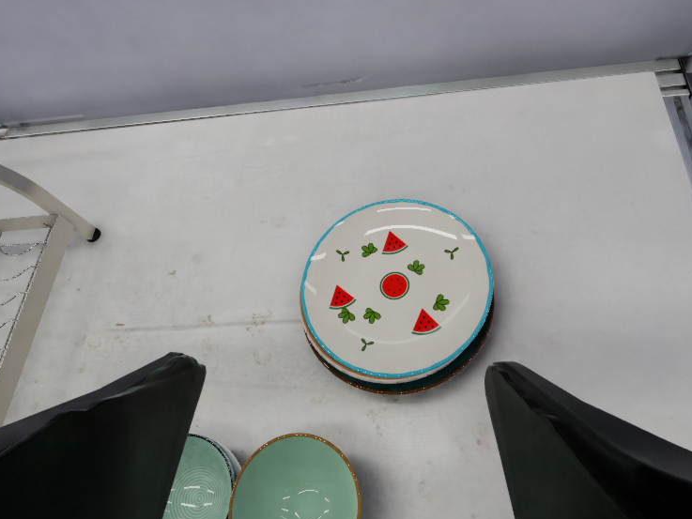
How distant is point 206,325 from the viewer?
602 millimetres

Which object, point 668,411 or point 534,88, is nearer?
point 668,411

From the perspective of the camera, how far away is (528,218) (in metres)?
0.579

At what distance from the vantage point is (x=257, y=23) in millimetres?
672

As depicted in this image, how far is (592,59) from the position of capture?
679 millimetres

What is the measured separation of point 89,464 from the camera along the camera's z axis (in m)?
0.093

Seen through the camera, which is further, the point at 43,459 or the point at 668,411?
the point at 668,411

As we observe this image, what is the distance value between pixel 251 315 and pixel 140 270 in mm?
188

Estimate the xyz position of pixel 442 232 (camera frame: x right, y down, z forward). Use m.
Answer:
(0.109, -0.031, 0.535)

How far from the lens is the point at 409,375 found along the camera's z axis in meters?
0.467

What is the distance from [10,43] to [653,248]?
3.082ft

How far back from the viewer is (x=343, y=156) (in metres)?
0.684

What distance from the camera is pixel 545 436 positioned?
105 mm

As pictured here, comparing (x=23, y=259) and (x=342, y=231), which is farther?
(x=23, y=259)

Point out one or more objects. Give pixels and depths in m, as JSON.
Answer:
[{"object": "silver metal dish rack", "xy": [51, 204], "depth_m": 0.630}, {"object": "white plate", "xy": [408, 309], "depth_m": 0.511}]

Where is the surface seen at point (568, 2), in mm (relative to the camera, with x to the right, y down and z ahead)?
(284, -328, 608)

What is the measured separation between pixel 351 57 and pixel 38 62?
501 millimetres

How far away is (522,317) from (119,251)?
1.805 ft
